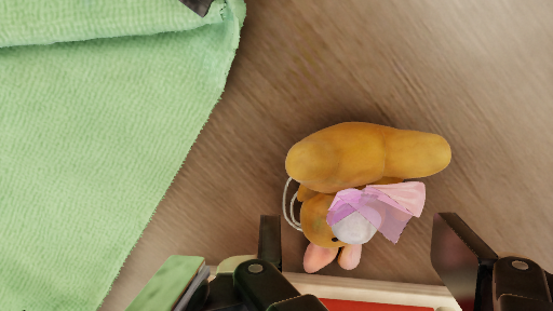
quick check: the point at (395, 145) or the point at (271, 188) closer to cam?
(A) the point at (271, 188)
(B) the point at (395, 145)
(B)
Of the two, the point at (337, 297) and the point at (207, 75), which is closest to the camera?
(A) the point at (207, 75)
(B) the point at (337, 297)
(A)
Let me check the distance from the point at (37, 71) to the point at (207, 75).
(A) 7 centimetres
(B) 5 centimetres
(A)
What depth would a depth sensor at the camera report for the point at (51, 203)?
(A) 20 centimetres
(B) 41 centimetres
(A)
